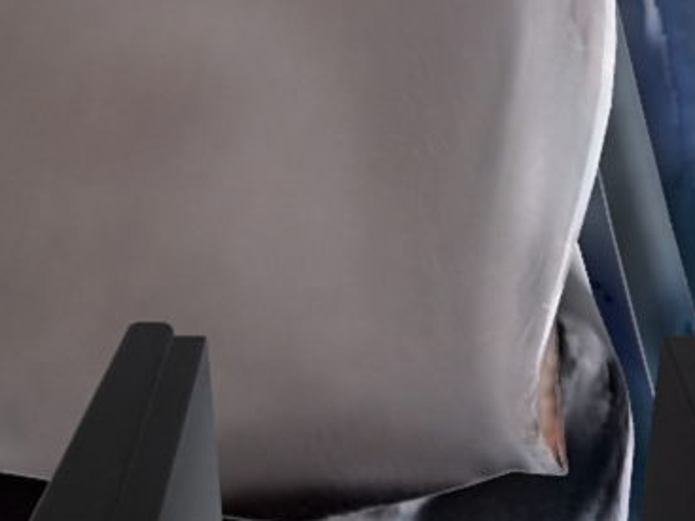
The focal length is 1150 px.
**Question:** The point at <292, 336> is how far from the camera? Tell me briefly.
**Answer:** It's roughly 185 mm from the lens.

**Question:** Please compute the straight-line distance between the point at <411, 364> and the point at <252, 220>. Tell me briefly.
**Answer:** Approximately 37 mm.

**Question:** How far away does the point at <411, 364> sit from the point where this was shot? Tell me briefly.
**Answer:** It's about 176 mm away.

